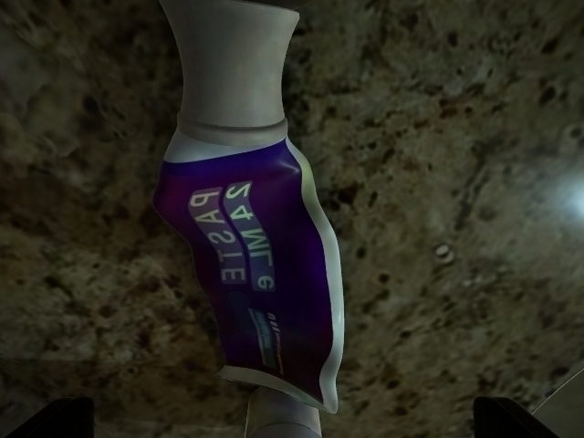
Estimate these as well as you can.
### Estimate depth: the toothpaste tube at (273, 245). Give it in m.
About 0.09 m.

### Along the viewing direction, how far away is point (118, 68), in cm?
About 8 cm.

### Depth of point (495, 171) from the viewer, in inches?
About 4 in.

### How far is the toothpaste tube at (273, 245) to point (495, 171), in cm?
About 9 cm.

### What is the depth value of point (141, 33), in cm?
About 8 cm.

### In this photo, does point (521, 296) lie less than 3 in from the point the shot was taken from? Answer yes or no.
No.

